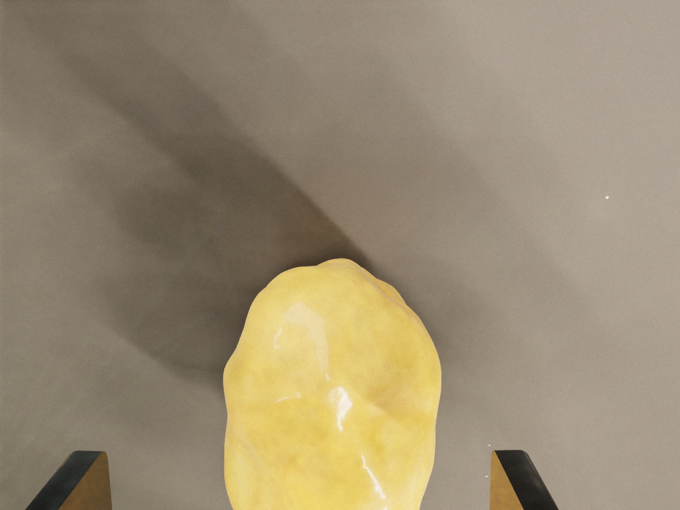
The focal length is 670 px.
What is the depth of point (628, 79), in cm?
17.2
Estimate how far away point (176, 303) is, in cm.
21.5
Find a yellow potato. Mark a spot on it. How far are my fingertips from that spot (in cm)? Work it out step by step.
Where the fingertips would meet: pixel (307, 467), depth: about 16.3 cm
Yellow potato: pixel (336, 384), depth: about 15.5 cm
Forward = object depth - fingertip depth = 15.5 - 16.3 = -0.8 cm
Right of the fingertips: about 0.7 cm
Down from the fingertips: about -2.2 cm
Total distance = sqrt(forward^2 + right^2 + down^2) = sqrt((-0.8)^2 + 0.7^2 + (-2.2)^2) = 2.4 cm
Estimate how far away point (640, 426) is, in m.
0.25
